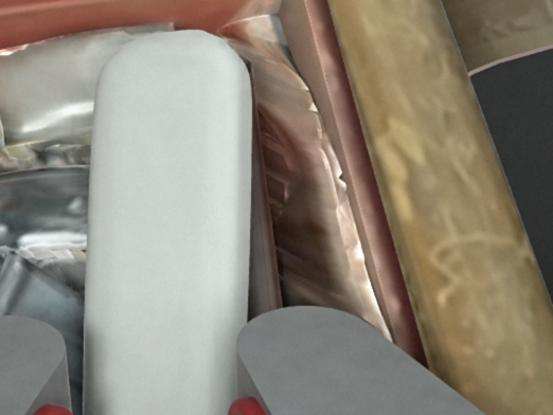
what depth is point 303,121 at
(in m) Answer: 0.191 m
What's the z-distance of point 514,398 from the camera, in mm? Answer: 190 mm
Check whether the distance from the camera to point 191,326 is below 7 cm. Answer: No
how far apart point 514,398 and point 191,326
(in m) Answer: 0.063 m
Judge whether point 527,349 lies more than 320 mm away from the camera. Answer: No
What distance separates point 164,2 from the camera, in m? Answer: 0.195 m
